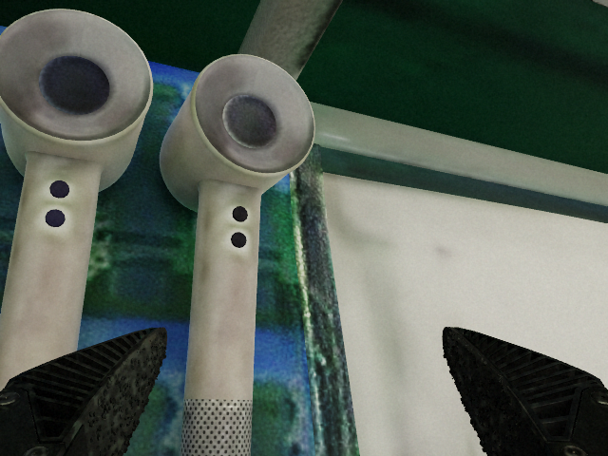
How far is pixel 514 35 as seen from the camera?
30.18 inches

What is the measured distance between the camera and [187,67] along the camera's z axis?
1.570ft

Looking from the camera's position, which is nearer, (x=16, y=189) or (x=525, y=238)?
(x=16, y=189)

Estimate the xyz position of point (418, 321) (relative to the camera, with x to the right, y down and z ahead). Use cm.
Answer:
(9.1, 7.4, 43.6)

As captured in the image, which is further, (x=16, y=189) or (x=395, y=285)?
(x=395, y=285)

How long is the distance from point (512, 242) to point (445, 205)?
0.256 feet

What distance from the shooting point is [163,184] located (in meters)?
0.404

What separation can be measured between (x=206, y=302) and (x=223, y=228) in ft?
0.144

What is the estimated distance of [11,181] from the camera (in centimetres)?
35.8

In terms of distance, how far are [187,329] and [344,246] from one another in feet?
0.487

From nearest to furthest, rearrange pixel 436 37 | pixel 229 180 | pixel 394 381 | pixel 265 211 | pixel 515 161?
pixel 229 180 → pixel 394 381 → pixel 265 211 → pixel 515 161 → pixel 436 37

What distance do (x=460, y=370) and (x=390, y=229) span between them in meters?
0.306

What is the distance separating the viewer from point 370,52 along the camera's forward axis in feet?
1.980

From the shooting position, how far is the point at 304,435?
0.351 meters

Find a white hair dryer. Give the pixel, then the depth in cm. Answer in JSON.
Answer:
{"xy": [218, 154], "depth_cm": 30.6}

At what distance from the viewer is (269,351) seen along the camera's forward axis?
1.218 feet

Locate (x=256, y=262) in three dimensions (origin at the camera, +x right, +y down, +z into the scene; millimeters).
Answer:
(-28, 21, 332)

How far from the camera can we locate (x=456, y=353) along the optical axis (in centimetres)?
17.6
